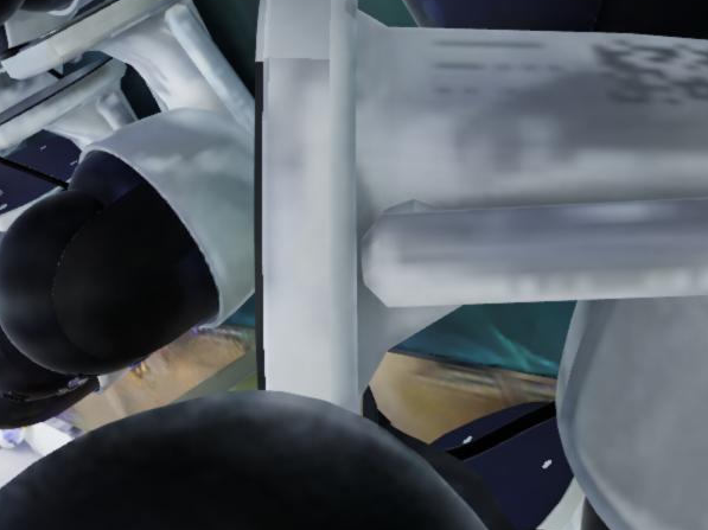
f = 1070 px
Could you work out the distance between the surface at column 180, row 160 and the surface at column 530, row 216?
The distance is about 36.6 cm.

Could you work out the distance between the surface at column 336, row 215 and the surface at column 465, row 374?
The distance is about 37.5 cm.

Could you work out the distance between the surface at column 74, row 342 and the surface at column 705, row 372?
The distance is about 36.1 cm.

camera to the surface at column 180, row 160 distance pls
Close to 49.3 cm.

